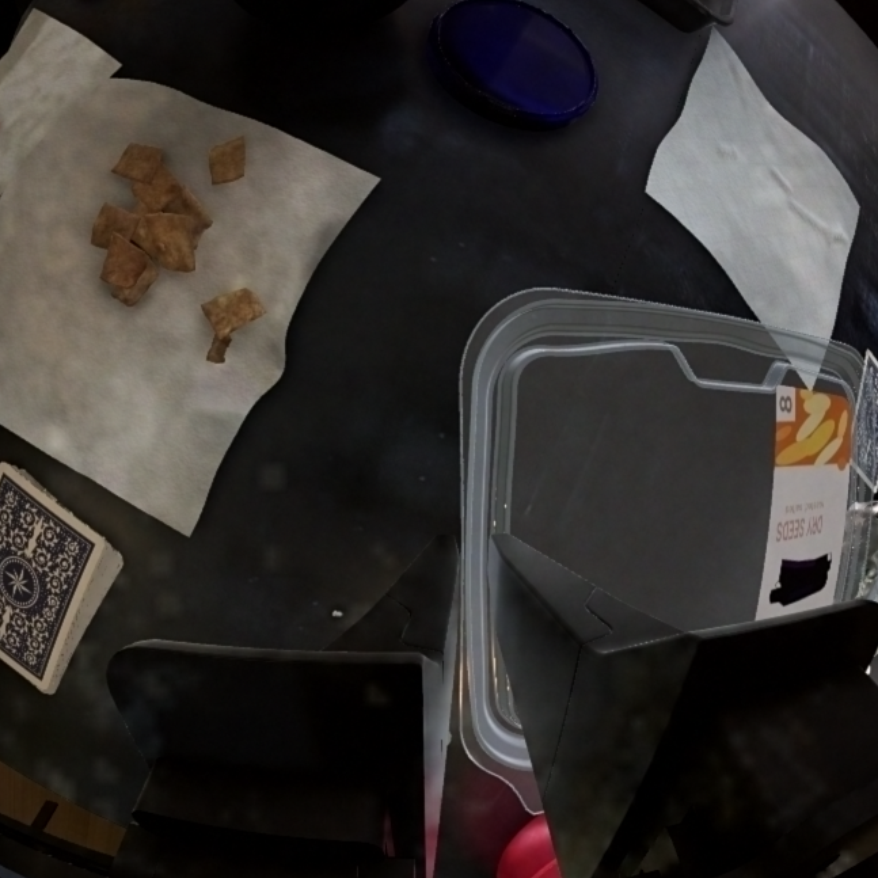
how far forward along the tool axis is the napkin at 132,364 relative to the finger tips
8.1 cm
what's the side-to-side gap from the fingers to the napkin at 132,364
left 12.4 cm
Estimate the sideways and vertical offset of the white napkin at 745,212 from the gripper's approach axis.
right 18.0 cm, up 12.0 cm
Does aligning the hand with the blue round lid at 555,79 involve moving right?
yes
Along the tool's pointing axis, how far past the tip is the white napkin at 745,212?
16.2 cm
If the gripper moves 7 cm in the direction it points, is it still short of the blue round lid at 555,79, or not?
yes
